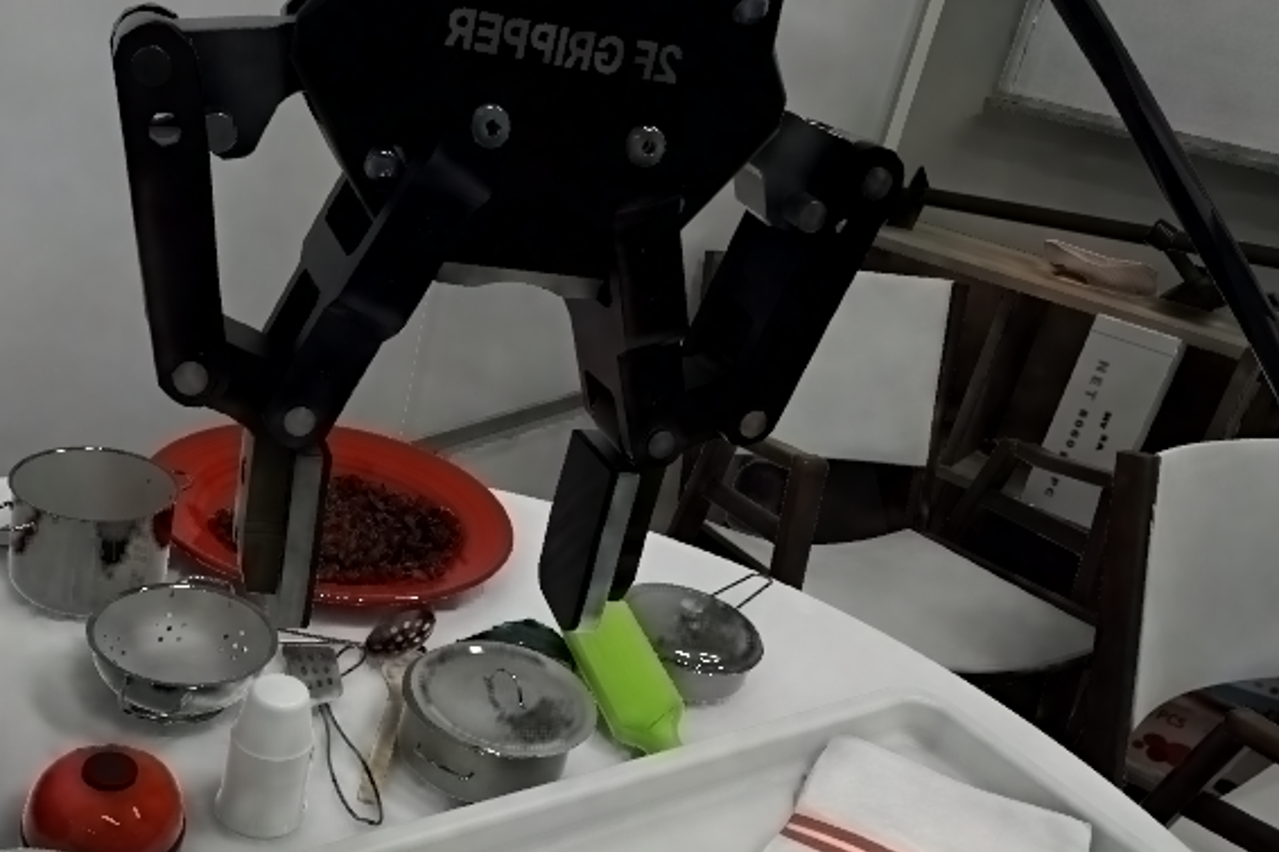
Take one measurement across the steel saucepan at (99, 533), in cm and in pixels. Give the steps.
Real span ≈ 9.6 cm
Opposite edges: (0, 504), (169, 554)
Apparent span = √((169 − 0)² + (554 − 504)²) = 176 px
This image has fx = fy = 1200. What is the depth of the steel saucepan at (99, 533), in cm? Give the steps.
Depth = focal length × real span ÷ apparent span = 1200 × 9.6 ÷ 176 = 65.5 cm
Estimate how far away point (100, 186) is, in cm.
93.8
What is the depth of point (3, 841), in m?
0.520
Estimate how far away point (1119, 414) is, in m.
1.794
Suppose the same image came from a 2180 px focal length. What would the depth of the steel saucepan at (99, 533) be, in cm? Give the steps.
Depth = focal length × real span ÷ apparent span = 2180 × 9.6 ÷ 176 = 118.9 cm
